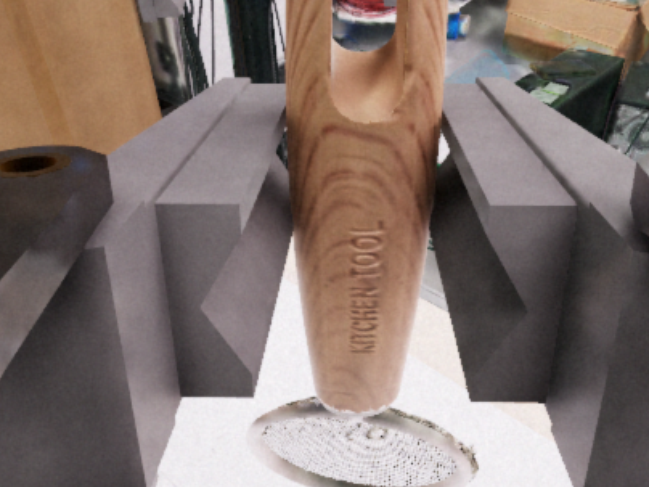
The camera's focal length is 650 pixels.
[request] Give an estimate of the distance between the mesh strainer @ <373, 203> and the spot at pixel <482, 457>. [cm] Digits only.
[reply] 54.1
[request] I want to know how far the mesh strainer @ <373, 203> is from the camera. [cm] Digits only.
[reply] 9.4
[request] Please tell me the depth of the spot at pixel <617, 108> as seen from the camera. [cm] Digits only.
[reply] 169.4
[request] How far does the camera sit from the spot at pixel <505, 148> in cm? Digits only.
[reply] 7.2
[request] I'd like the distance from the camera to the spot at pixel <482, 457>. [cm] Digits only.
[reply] 57.8
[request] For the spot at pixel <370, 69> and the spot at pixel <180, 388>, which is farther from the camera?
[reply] spot at pixel <370, 69>
